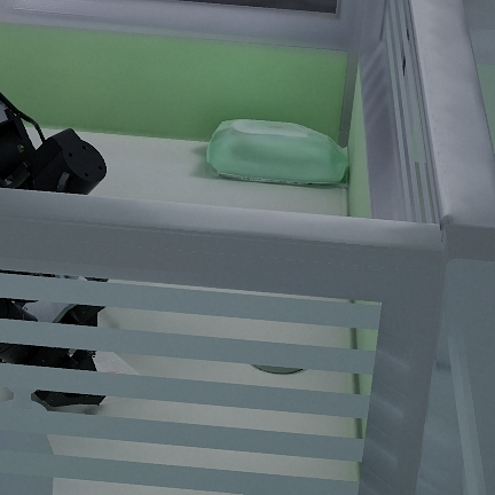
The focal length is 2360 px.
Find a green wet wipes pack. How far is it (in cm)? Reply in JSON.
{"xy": [289, 149], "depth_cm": 302.3}
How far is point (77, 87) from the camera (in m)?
3.13
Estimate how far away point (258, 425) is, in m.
2.47
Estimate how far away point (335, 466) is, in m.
2.40
